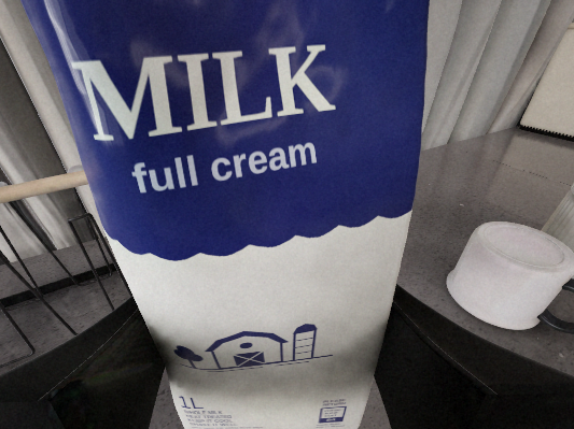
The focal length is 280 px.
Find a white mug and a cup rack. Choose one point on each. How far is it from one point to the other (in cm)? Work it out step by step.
White mug: pixel (523, 260), depth ≈ 27.4 cm
Cup rack: pixel (14, 191), depth ≈ 23.7 cm
Difference across the image ≈ 47.3 cm
Depth difference = 27.4 - 23.7 = 3.7 cm
Total distance = √(difference across the image² + depth difference²) = √(47.3² + 3.7²) = 47.4 cm
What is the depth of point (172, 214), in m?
0.045
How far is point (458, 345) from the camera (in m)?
0.061
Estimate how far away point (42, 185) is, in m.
0.244
